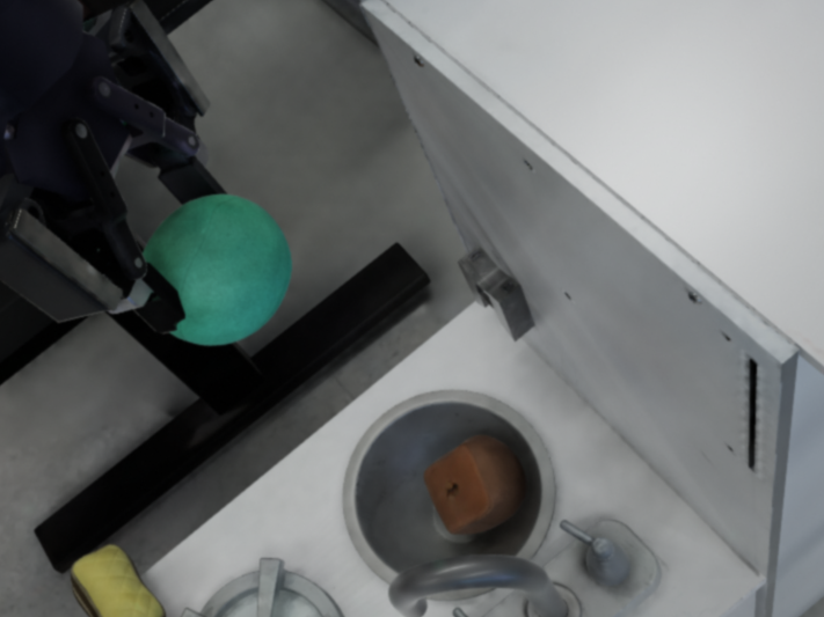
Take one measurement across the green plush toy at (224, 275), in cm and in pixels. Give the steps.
Real span ~ 6.5 cm
Edge pixels: (199, 198), (245, 339)
Span in the image = sqrt((245 - 199)**2 + (339 - 198)**2) = 148 px
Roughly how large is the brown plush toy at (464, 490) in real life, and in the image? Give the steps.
Real span ~ 7.5 cm
Edge pixels: (434, 506), (520, 463)
Span in the image = sqrt((520 - 434)**2 + (506 - 463)**2) = 96 px
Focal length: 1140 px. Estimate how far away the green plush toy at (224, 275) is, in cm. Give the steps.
Depth = focal length * real span / span in the image = 1140 * 6.5 / 148 = 50.1 cm
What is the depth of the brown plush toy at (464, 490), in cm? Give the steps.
Depth = focal length * real span / span in the image = 1140 * 7.5 / 96 = 89.1 cm
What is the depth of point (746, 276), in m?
0.475
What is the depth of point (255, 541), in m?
0.906
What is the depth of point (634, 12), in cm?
55.3
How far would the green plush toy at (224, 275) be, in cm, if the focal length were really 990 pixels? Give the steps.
Depth = focal length * real span / span in the image = 990 * 6.5 / 148 = 43.5 cm
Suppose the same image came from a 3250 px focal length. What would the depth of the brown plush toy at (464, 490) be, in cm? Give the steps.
Depth = focal length * real span / span in the image = 3250 * 7.5 / 96 = 253.9 cm
